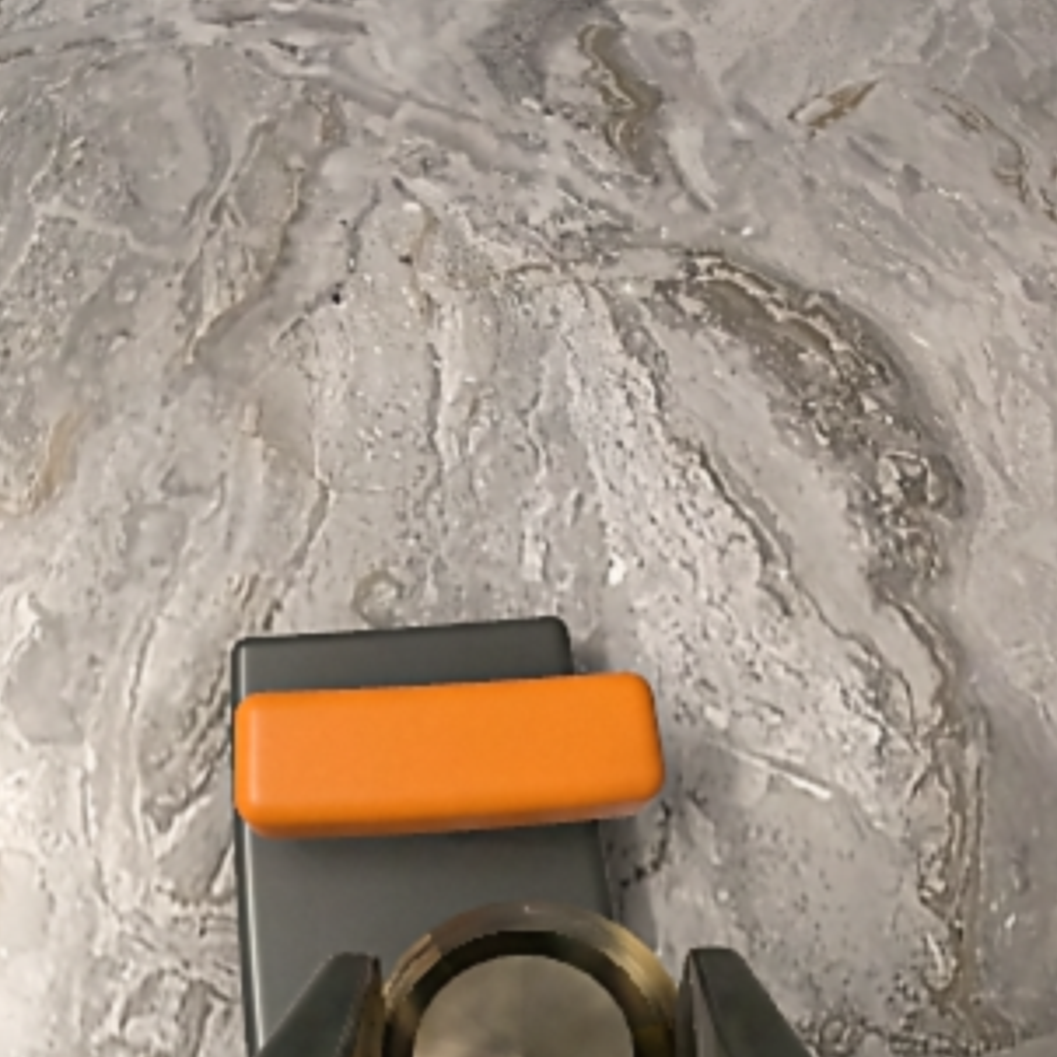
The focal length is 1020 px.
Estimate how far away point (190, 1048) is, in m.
0.163
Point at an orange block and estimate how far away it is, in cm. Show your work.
Location: (498, 757)
Opposite edges: (234, 769), (661, 744)
Size in pixels = √((661 - 234)² + (769 - 744)²) = 428 px
Real size ≈ 7.2 cm
Distance from the camera = focal length × real size / size in pixels = 1020 × 7.2 / 428 = 17.2 cm
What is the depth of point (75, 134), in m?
0.301
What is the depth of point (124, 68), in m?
0.322
